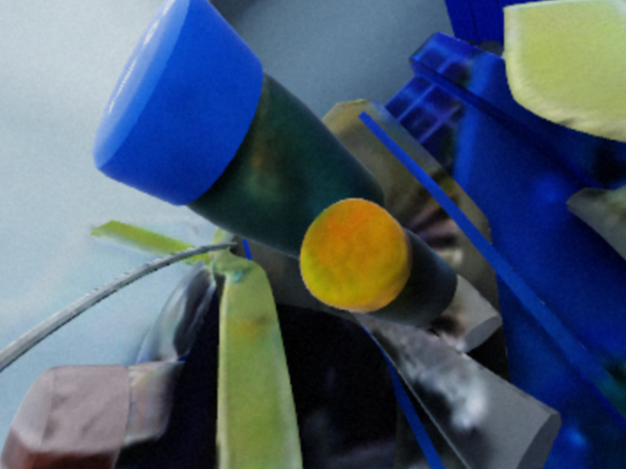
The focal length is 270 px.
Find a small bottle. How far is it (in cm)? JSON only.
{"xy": [351, 252], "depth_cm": 8.1}
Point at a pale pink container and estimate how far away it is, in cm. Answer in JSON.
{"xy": [112, 425], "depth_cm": 16.9}
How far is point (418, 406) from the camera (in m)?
0.133
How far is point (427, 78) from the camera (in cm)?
19.0
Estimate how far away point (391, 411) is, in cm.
13.8
